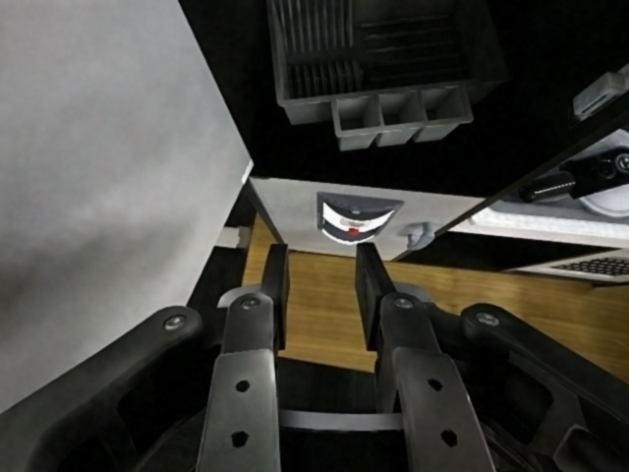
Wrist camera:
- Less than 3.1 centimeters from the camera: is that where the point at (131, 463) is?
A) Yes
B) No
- B) No
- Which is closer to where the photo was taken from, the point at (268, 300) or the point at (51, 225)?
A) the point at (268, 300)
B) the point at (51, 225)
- A) the point at (268, 300)
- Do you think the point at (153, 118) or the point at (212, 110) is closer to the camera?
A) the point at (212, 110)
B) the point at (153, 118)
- B) the point at (153, 118)
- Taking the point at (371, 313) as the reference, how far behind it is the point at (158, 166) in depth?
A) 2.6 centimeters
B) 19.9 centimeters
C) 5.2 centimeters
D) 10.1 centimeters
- D) 10.1 centimeters
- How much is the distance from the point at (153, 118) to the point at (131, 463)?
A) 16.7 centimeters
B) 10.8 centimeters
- A) 16.7 centimeters
